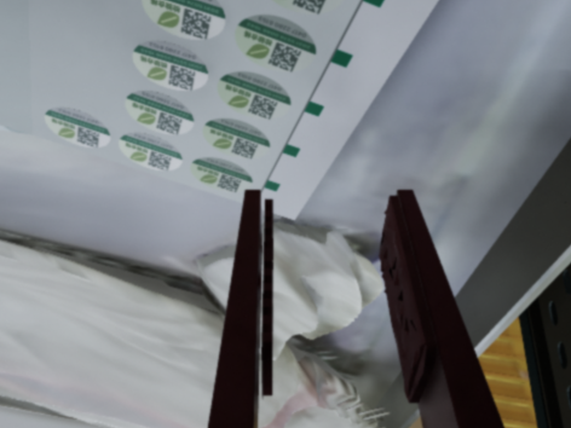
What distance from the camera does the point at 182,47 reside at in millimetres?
154

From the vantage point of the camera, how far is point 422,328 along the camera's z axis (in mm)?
105

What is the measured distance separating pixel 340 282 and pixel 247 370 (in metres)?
0.136

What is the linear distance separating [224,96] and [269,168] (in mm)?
35

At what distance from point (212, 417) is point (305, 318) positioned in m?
0.158

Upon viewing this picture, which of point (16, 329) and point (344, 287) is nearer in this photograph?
point (344, 287)

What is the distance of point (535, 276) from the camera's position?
0.191 metres

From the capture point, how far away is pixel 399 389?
347mm

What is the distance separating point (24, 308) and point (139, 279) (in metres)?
0.105

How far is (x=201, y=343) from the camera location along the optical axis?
0.918 ft

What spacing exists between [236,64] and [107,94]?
4.7 cm

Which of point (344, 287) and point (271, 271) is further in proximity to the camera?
point (344, 287)

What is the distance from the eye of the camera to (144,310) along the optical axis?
10.82 inches

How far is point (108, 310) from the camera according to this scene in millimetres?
285

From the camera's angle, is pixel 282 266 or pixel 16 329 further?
pixel 16 329

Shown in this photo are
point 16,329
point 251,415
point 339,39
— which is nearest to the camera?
point 251,415

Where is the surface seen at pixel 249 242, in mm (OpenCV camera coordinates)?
(-8, 6, 120)

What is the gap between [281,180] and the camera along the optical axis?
19.6 cm

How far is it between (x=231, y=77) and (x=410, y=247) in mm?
77

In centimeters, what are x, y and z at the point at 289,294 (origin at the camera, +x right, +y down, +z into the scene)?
(0.2, 3.5, 24.0)

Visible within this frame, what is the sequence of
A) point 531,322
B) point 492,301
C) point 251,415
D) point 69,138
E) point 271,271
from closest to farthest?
point 251,415 < point 271,271 < point 69,138 < point 492,301 < point 531,322

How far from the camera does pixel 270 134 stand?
0.586 feet

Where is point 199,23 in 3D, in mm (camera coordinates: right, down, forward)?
(-24, -53, 147)
